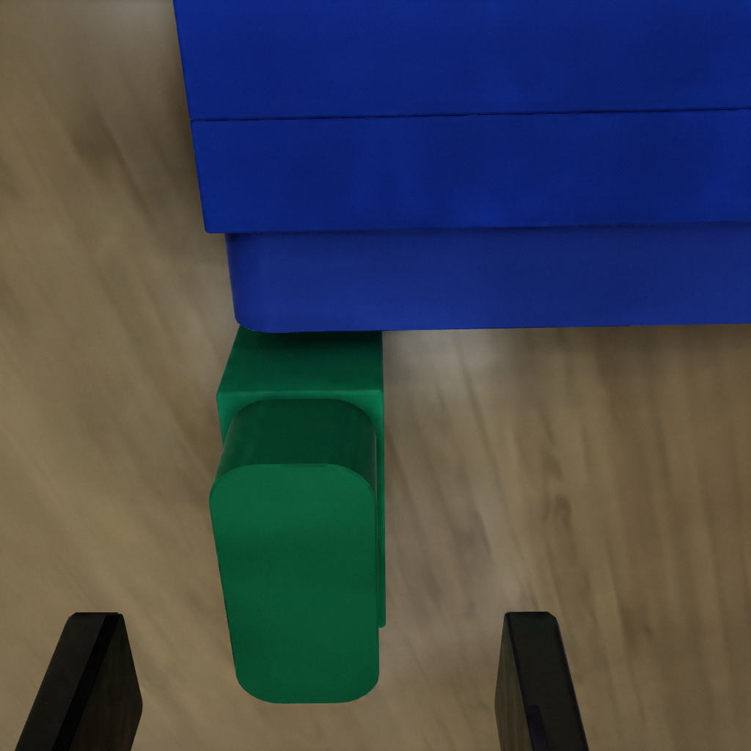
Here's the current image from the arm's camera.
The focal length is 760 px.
From the tips of the fingers, how far forward along the approach axis is the blue block located at [548, 240], in inches? A rough figure will do.
around 2 in

How far is the fingertip position from the green block located at [284, 480], in inches? A rough figure will do.
around 1 in

Homework: in the wrist camera image, how far above or below the gripper axis is pixel [720, 730], in inches? A rough figure will do.
5 in down

Left or right of the claw is pixel [16, 272]?
left

alignment move for the blue block located at [548, 240], in inches? A rough figure will do.
2 in to the right; 2 in up

